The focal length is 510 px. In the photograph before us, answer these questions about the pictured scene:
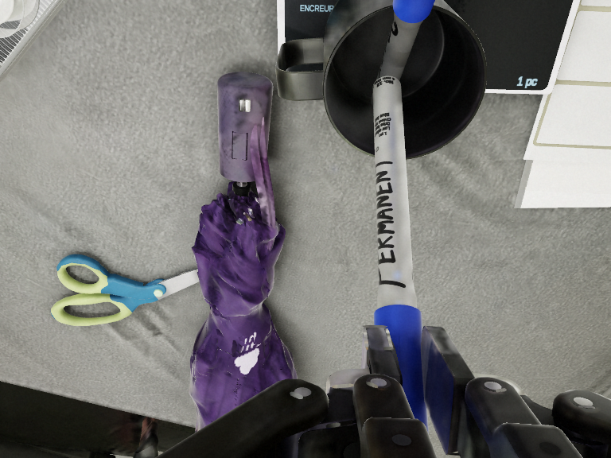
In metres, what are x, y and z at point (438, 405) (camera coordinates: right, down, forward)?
(0.038, 0.050, 0.143)

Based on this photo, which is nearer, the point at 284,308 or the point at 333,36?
the point at 333,36

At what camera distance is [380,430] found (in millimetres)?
95

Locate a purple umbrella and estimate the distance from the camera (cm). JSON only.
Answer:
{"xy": [234, 374], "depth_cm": 47.6}

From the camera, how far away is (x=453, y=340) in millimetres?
538

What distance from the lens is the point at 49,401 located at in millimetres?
1056

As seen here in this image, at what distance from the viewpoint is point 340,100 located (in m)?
0.300

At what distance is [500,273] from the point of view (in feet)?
1.582

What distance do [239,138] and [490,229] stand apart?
0.242 meters

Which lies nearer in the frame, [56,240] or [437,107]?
[437,107]

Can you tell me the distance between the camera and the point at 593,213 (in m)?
0.438

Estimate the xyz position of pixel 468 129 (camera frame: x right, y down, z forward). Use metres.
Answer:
(0.127, -0.078, 0.395)

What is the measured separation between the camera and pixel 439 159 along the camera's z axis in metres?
0.409

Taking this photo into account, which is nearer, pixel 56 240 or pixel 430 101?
pixel 430 101

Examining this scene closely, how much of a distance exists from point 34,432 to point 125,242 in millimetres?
909

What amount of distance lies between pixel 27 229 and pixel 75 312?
107 millimetres

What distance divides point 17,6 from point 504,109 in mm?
350

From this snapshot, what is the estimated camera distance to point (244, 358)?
1.555ft
